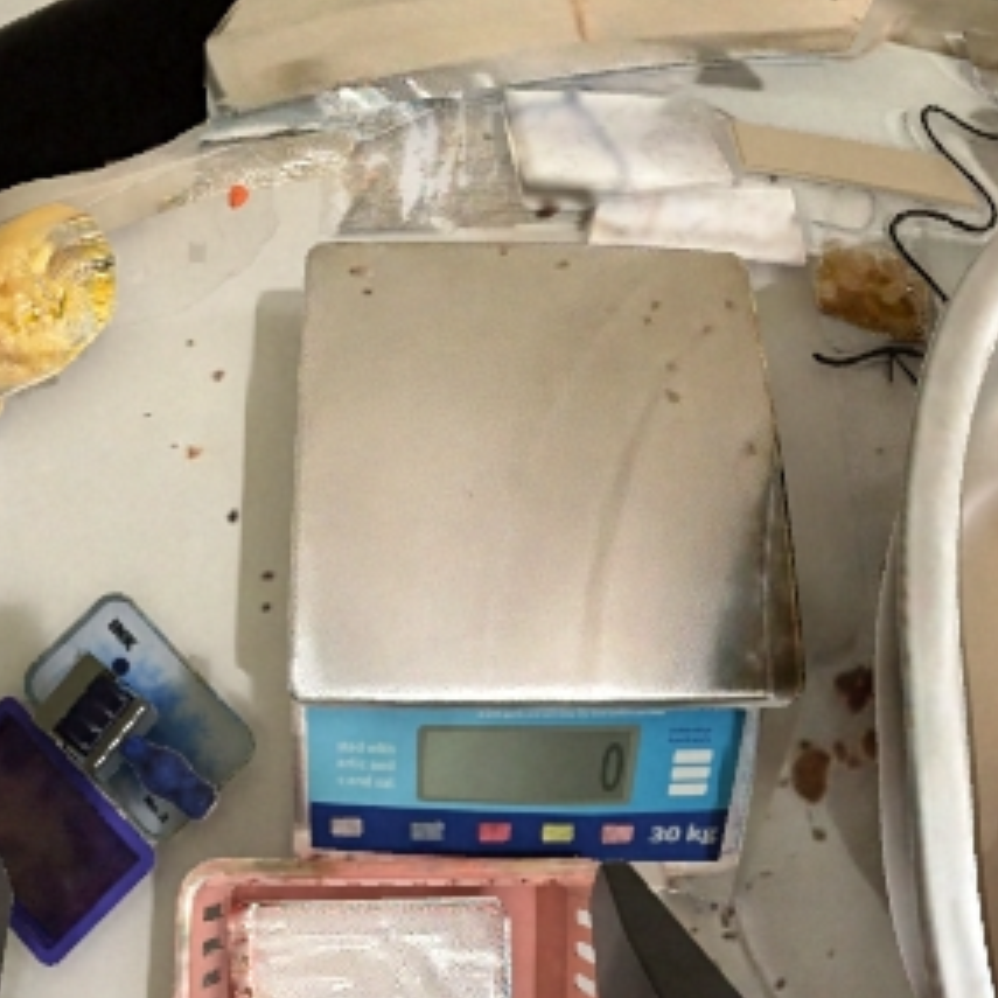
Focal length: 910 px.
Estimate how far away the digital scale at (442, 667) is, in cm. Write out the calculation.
Real size ≈ 19.3 cm
Opposite edges: (290, 558), (798, 578)
Size in the image = √((798 − 290)² + (578 − 558)²) = 508 px
Distance = focal length × real size / size in the image = 910 × 19.3 / 508 = 34.6 cm
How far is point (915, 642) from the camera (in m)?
0.247
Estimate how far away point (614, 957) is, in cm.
11.1
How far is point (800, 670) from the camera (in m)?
0.313
